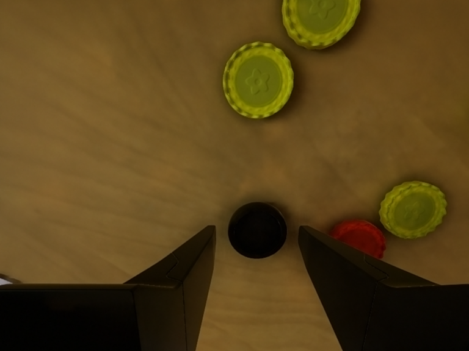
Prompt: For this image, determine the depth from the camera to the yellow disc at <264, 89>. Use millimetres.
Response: around 94mm

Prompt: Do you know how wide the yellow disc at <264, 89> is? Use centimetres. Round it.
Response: around 3cm

